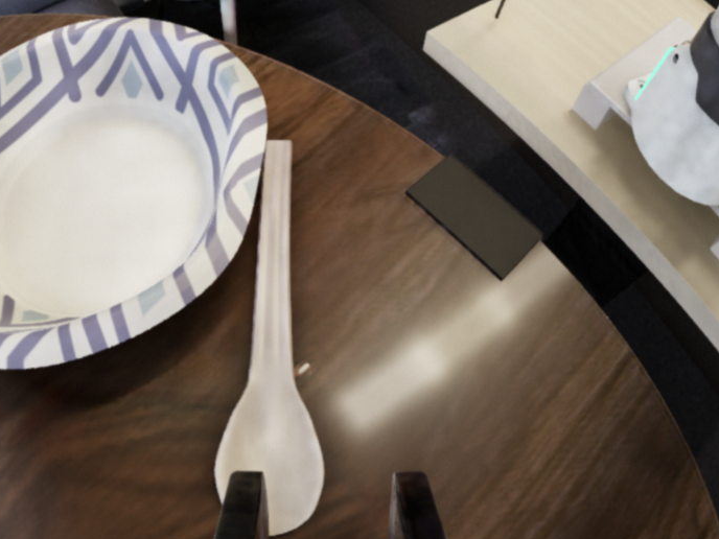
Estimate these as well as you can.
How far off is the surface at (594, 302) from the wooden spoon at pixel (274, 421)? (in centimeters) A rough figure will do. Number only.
13

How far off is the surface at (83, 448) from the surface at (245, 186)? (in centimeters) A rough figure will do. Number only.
11

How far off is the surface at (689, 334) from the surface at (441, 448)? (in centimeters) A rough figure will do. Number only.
152

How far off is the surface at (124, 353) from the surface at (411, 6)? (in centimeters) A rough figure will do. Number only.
191

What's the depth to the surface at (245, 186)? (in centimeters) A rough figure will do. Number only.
17

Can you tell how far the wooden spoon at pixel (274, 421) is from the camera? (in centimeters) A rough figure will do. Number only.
17

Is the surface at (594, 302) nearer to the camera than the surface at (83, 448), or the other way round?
surface at (83, 448)

